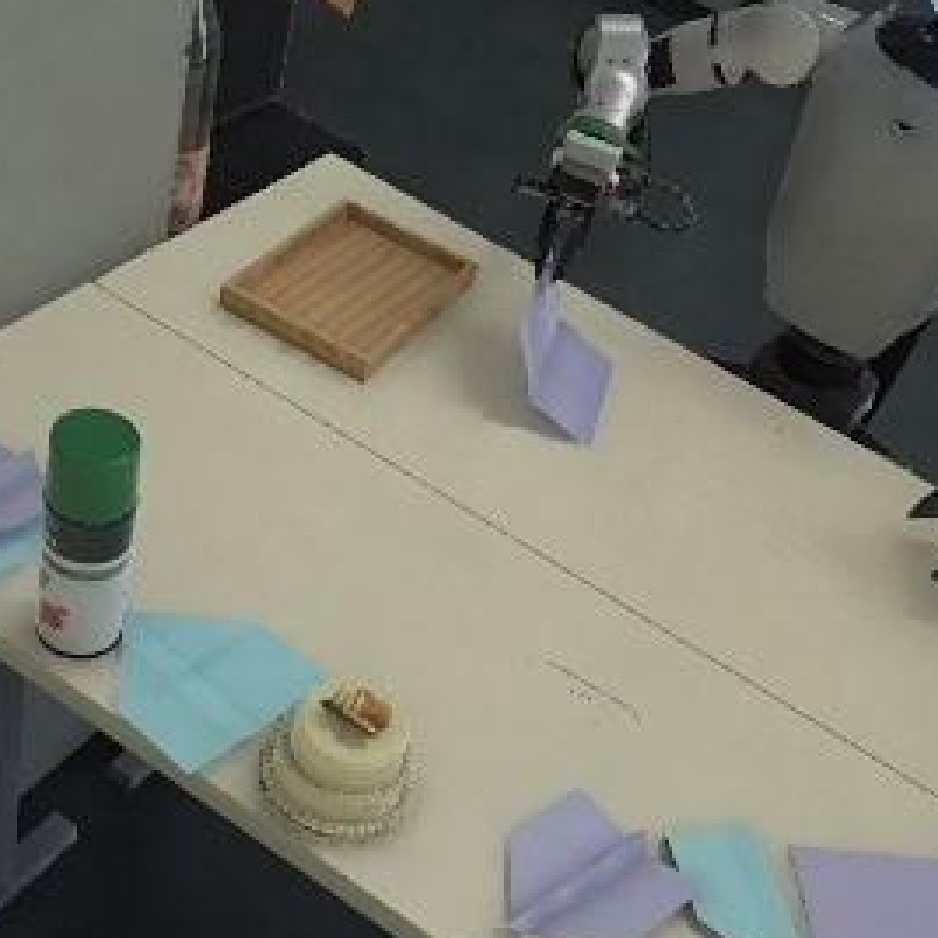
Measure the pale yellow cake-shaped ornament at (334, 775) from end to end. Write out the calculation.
Physical size ~ 10.7 cm
Edges: (289, 822), (402, 708)
Size in pixels = sqrt((402 - 289)**2 + (822 - 708)**2) = 161 px
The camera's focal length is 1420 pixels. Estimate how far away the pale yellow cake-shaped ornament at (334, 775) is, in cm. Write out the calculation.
Depth = focal length * physical size / size in pixels = 1420 * 10.7 / 161 = 94.4 cm
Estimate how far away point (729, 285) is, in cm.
313.4
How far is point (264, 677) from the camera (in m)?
1.032
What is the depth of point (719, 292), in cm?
310.4
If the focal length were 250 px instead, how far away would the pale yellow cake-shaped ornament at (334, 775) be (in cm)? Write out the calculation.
Depth = focal length * physical size / size in pixels = 250 * 10.7 / 161 = 16.6 cm
